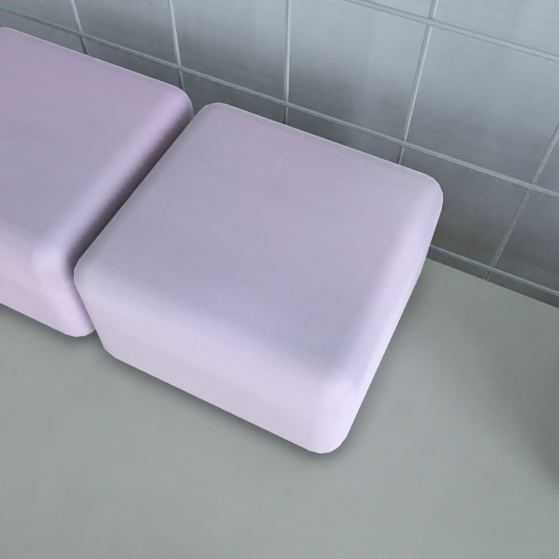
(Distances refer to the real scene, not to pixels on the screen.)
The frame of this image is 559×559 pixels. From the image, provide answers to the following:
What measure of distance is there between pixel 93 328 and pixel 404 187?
160 millimetres

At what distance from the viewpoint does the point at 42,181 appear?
11.19 inches

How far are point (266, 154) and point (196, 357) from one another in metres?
0.096

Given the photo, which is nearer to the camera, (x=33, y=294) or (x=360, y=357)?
(x=360, y=357)

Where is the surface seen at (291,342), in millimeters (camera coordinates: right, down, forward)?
(4, 23, 242)

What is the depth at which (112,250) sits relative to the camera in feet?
0.867

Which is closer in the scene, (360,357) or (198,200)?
(360,357)

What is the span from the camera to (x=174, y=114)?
0.314 metres

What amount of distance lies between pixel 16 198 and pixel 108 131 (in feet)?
0.171

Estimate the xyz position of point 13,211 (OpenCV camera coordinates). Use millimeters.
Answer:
(-111, -28, 275)

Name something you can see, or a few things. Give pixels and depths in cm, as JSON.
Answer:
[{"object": "pink boxes", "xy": [318, 286], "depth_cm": 25.6}]

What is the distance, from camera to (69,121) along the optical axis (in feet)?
0.999

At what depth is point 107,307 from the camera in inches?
10.37

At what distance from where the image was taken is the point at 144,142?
30.1 cm

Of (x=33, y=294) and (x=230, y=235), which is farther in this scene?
(x=33, y=294)

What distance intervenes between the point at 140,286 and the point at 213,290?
2.8 centimetres

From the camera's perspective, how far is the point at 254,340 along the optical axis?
243 mm

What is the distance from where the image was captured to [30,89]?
0.316 m
